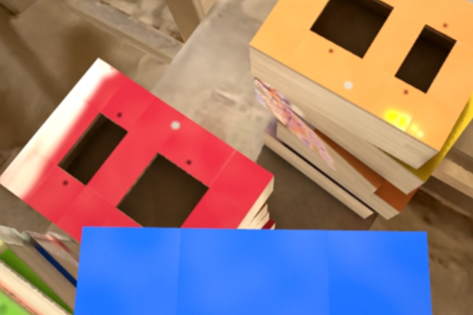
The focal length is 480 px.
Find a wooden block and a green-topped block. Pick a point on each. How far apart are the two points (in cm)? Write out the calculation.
Wooden block: pixel (346, 160), depth ≈ 31.6 cm
Green-topped block: pixel (57, 284), depth ≈ 27.8 cm
Gap in the image plane ≈ 18.7 cm
Depth gap = 31.6 − 27.8 = 3.8 cm
Total distance = √(gap in the image plane² + depth gap²) = √(18.7² + 3.8²) = 19.1 cm
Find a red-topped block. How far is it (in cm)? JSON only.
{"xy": [76, 160], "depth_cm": 27.6}
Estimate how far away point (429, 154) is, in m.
0.248
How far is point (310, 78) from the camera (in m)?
0.249
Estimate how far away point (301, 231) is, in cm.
11.5
